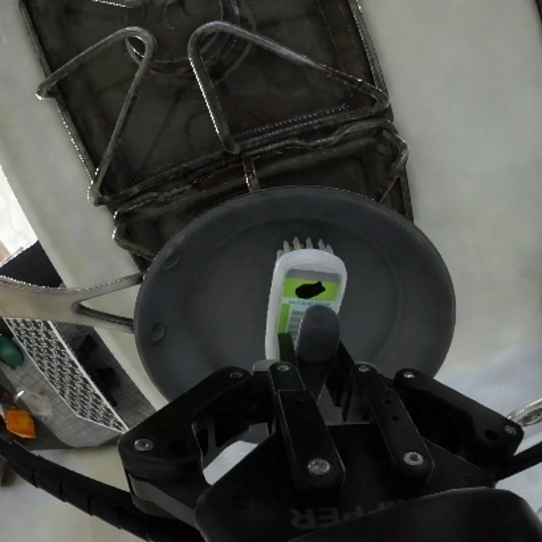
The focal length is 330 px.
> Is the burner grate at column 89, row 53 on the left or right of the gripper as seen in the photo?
Left.
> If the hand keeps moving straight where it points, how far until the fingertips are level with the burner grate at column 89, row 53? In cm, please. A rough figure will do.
2 centimetres.
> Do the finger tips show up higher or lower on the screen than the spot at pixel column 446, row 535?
Higher.
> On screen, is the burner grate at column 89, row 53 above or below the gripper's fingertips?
Above.
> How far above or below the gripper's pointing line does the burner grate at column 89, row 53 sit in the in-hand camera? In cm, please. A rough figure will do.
Up by 18 centimetres.
